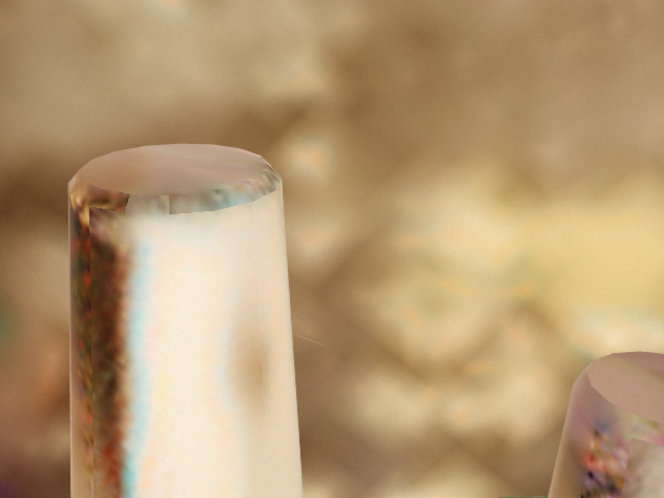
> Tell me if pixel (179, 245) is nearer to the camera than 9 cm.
no
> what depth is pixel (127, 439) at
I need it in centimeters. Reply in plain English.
Pixel (127, 439) appears at a camera distance of 15.4 cm.
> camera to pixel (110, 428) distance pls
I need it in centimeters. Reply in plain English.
Measured from the camera, pixel (110, 428) is 15.5 cm away.
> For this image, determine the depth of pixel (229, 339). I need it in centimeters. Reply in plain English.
The depth of pixel (229, 339) is 15.1 cm.
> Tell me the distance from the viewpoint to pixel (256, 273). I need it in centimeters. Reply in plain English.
Pixel (256, 273) sits 15.1 cm from the camera.
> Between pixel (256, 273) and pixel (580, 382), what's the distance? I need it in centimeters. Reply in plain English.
The straight-line distance between pixel (256, 273) and pixel (580, 382) is 6.9 cm.
